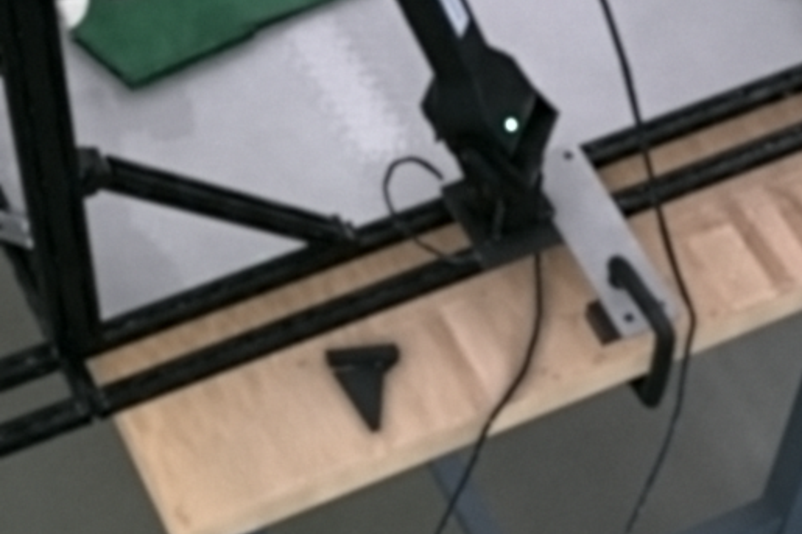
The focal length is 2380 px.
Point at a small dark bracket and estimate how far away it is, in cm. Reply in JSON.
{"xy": [357, 385], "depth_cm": 189.4}
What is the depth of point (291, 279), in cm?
193.6
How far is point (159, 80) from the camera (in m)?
2.027
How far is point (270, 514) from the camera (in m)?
1.856
